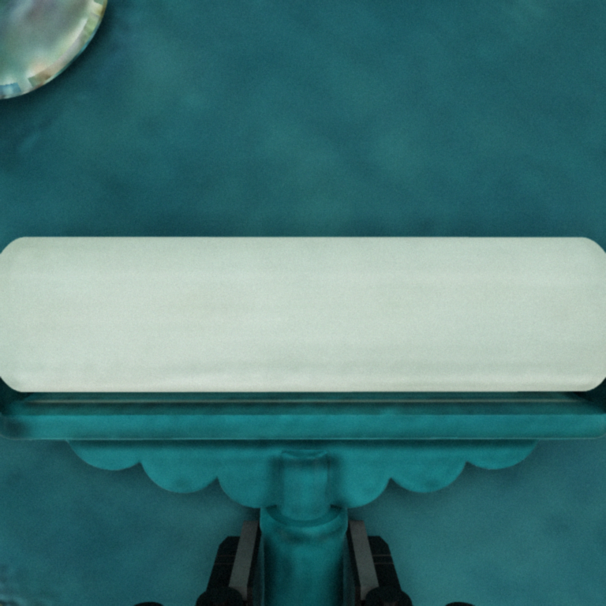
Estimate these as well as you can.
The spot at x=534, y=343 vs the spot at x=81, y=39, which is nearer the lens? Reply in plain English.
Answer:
The spot at x=534, y=343 is the nearer one.
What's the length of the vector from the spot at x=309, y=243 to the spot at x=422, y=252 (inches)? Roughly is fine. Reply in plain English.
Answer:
Just about 1 in.
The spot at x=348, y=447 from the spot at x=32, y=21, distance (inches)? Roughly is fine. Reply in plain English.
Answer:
That's roughly 6 in.
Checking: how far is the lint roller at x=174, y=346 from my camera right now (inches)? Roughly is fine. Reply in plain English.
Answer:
Roughly 5 in.
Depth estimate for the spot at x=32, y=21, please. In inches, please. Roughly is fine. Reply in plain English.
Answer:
The camera is 6 in from the spot at x=32, y=21.
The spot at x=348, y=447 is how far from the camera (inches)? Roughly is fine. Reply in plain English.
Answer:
Depth: 6 in.
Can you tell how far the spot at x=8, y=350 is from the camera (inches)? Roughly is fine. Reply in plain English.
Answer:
Somewhere near 5 in.
